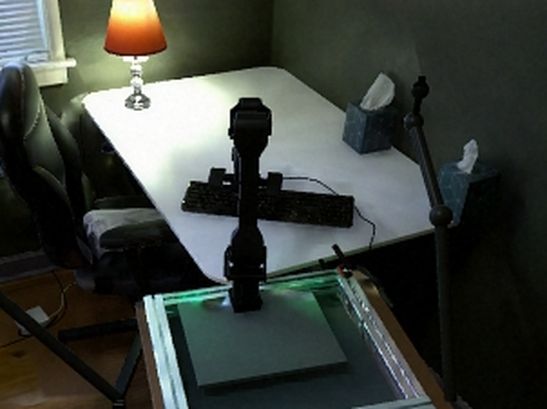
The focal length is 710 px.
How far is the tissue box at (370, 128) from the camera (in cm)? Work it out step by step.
Actual size ≈ 15.4 cm
Opposite edges: (344, 124), (394, 133)
Apparent size = √((394 − 344)² + (133 − 124)²) = 51 px
Distance from the camera = focal length × actual size ÷ apparent size = 710 × 15.4 ÷ 51 = 214.4 cm
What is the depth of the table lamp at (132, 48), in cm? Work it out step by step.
Actual size ≈ 17.3 cm
Opposite edges: (105, 43), (157, 53)
Apparent size = √((157 − 105)² + (53 − 43)²) = 53 px
Distance from the camera = focal length × actual size ÷ apparent size = 710 × 17.3 ÷ 53 = 231.8 cm
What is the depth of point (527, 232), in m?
1.80
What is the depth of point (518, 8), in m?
1.65
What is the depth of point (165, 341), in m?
1.46
